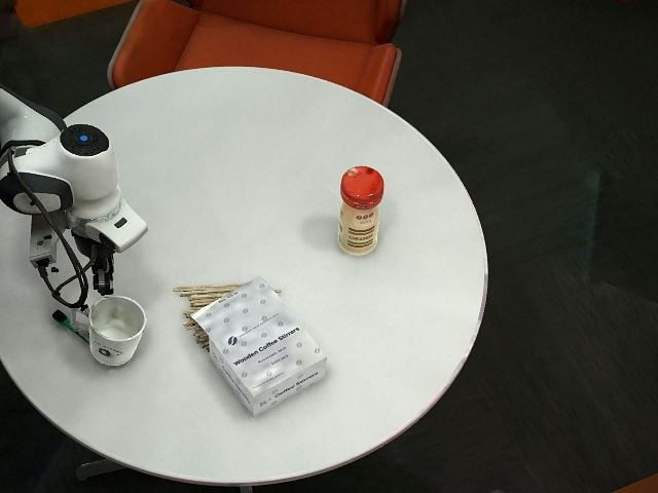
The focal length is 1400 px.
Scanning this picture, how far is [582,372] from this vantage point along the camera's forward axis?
10.813 ft

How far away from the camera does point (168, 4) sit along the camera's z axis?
3146 mm

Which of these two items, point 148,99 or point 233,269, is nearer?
point 233,269

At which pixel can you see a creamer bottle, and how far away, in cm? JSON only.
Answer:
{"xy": [362, 237], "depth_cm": 248.5}

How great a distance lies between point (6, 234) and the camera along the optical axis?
8.255 ft

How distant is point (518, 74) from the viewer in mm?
3849

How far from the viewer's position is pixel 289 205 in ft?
8.497

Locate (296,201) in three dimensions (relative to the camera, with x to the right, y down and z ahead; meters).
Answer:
(-0.060, -0.083, 2.596)

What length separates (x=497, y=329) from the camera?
3352mm

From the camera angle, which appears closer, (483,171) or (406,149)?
(406,149)

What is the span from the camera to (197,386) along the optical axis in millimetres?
2354

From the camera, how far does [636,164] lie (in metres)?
3.684

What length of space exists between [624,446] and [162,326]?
4.155 feet

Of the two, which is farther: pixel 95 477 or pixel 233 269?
pixel 95 477

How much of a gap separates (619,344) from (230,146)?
1.191 meters

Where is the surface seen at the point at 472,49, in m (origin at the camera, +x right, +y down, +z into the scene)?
(0.398, -0.546, 3.893)

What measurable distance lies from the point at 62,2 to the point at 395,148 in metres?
1.570

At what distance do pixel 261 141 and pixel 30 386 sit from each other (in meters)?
0.664

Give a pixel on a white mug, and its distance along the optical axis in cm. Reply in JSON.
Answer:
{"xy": [119, 325], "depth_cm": 238.7}
